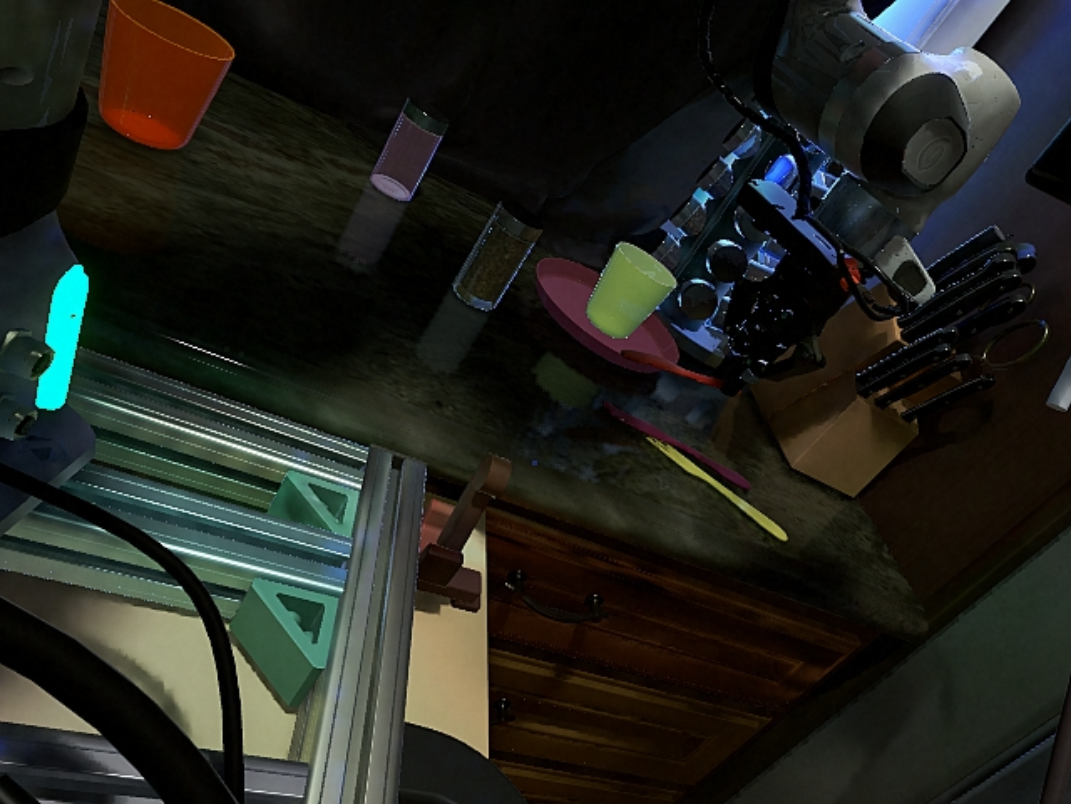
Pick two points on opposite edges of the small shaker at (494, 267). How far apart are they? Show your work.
Actual size ~ 4.2 cm
Opposite edges: (470, 253), (511, 278)
Apparent size = sqrt((511 - 470)**2 + (278 - 253)**2) = 48 px
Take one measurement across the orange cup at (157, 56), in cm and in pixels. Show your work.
Actual size ~ 10.4 cm
Opposite edges: (120, 132), (180, 11)
Apparent size = sqrt((180 - 120)**2 + (132 - 11)**2) = 135 px
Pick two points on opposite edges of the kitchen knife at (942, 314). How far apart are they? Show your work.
Actual size ~ 12.4 cm
Opposite edges: (900, 337), (1020, 274)
Apparent size = sqrt((1020 - 900)**2 + (337 - 274)**2) = 136 px
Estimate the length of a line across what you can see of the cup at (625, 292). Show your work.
Actual size ~ 6.7 cm
Opposite edges: (602, 271), (649, 314)
Apparent size = sqrt((649 - 602)**2 + (314 - 271)**2) = 64 px
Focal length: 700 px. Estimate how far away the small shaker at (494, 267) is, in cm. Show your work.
Distance from the camera = focal length * actual size / apparent size = 700 * 4.2 / 48 = 61.2 cm
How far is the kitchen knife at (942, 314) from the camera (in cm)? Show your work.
Distance from the camera = focal length * actual size / apparent size = 700 * 12.4 / 136 = 63.8 cm
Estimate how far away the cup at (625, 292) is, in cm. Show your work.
Distance from the camera = focal length * actual size / apparent size = 700 * 6.7 / 64 = 73.3 cm
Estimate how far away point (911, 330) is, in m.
0.717
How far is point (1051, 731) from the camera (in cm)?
61.5
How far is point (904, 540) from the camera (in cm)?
77.6
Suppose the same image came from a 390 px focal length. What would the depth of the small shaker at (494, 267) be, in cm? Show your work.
Distance from the camera = focal length * actual size / apparent size = 390 * 4.2 / 48 = 34.1 cm
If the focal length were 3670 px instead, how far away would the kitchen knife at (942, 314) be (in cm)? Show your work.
Distance from the camera = focal length * actual size / apparent size = 3670 * 12.4 / 136 = 334.6 cm
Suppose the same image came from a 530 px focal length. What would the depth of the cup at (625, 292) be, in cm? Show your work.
Distance from the camera = focal length * actual size / apparent size = 530 * 6.7 / 64 = 55.5 cm
